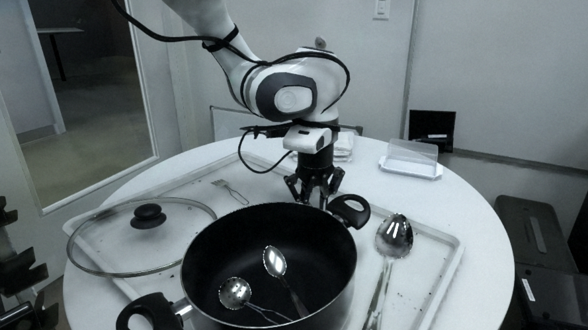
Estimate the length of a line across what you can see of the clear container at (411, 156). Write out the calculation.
Actual span: about 13.6 cm
Endpoints: (386, 152), (437, 160)
Span in pixels = sqrt((437 - 386)^2 + (160 - 152)^2) = 52 px
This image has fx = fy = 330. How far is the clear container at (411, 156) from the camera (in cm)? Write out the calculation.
Distance = focal length * actual span / span in pixels = 330 * 13.6 / 52 = 86.3 cm
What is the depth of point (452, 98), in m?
1.433
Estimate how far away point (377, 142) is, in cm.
112.4
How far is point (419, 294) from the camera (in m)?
0.533
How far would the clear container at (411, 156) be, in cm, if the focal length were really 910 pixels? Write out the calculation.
Distance = focal length * actual span / span in pixels = 910 * 13.6 / 52 = 238.0 cm
